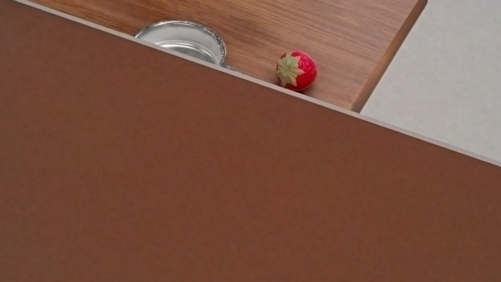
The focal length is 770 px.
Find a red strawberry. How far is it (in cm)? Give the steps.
Pixel: (298, 76)
Opposite edges: (278, 81), (312, 59)
Span in the image = sqrt((312 - 278)**2 + (81 - 59)**2) = 40 px
Actual span ~ 4.0 cm
Distance from the camera = focal length * actual span / span in the image = 770 * 4.0 / 40 = 77.0 cm
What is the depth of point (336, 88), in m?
0.801
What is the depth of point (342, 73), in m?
0.821
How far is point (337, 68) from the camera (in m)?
0.826
